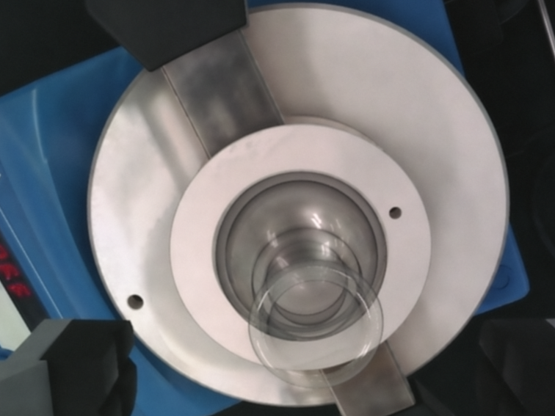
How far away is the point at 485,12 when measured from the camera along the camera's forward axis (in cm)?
23.0

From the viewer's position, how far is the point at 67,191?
0.710 feet

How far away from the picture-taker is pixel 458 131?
0.180 m

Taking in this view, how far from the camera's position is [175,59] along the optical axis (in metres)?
0.153

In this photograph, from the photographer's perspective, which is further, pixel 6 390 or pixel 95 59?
pixel 95 59

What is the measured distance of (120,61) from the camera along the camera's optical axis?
8.30 inches

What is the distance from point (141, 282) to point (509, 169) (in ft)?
0.623

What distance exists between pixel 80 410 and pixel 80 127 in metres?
0.152

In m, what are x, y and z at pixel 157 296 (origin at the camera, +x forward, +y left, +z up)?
(0.196, 0.043, -0.031)

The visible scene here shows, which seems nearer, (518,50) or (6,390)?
(6,390)

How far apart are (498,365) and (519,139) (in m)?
0.175

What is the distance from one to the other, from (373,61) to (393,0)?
0.047m

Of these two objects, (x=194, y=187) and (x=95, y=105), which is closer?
(x=194, y=187)

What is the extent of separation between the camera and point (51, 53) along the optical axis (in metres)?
0.265

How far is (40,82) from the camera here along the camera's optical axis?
207 millimetres

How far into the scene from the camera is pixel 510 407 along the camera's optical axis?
0.288ft

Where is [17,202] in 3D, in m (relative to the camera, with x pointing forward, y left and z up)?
(0.225, 0.105, 0.002)
